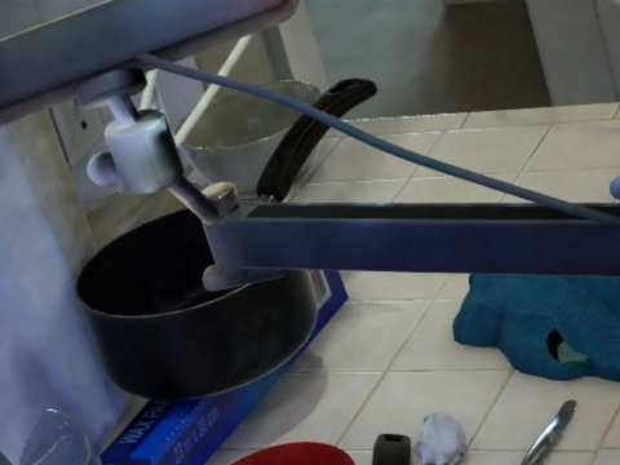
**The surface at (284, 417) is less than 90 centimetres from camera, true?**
No.

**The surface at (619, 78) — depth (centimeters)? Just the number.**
347

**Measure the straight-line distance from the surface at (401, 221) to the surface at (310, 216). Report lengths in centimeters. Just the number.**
5

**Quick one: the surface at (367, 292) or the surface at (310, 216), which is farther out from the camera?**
surface at (367, 292)

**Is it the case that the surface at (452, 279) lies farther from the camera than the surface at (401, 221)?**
Yes.

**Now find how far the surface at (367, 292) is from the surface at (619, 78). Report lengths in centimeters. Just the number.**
146

